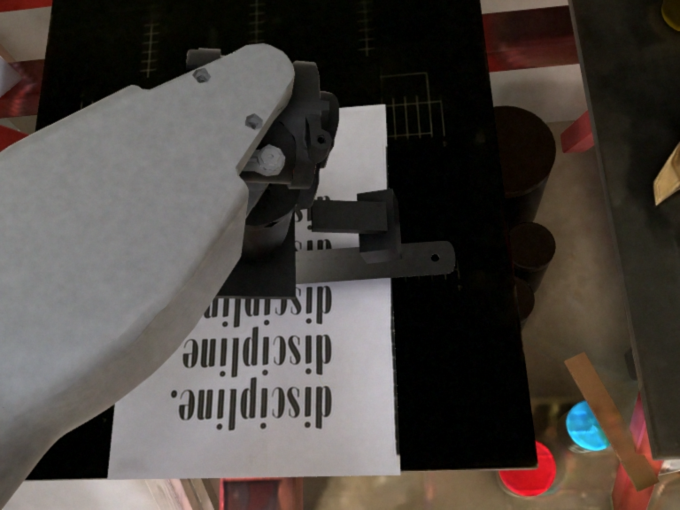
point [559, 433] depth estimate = 1307 mm
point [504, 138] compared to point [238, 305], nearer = point [238, 305]
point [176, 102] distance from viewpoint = 295 mm
